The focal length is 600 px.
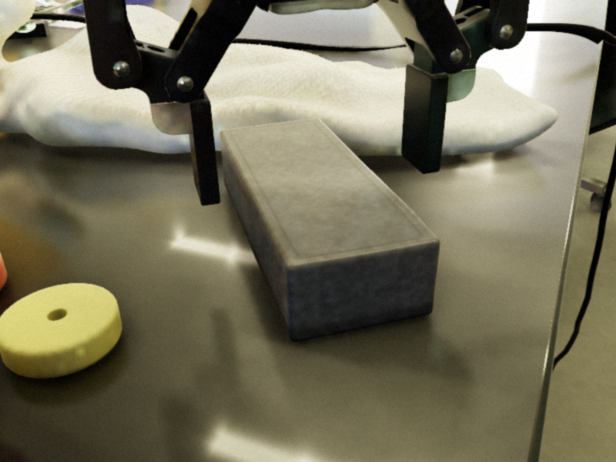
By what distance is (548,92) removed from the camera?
16.42 inches

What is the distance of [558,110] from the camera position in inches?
15.10

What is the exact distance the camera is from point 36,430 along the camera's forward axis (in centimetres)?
16.0

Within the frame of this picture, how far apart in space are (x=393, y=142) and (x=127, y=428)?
188mm

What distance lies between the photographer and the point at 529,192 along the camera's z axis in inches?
11.06

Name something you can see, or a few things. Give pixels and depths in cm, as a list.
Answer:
- gray block (306,249): 18.3 cm
- small yellow disc (26,339): 17.7 cm

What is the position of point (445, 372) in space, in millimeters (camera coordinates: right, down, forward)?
(40, 41, 177)

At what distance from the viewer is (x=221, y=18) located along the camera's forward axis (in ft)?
0.579

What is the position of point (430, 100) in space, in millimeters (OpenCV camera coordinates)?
(43, -46, 216)

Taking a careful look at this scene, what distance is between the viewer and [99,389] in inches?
6.84

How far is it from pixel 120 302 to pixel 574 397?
3.776 feet

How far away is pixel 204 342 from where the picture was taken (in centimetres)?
19.2

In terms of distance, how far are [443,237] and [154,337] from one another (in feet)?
0.399

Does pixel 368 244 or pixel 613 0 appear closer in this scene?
pixel 368 244

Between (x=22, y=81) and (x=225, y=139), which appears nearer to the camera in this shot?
(x=225, y=139)

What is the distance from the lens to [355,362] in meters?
0.182

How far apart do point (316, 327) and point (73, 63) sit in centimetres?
24.9

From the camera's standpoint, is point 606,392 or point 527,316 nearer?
point 527,316
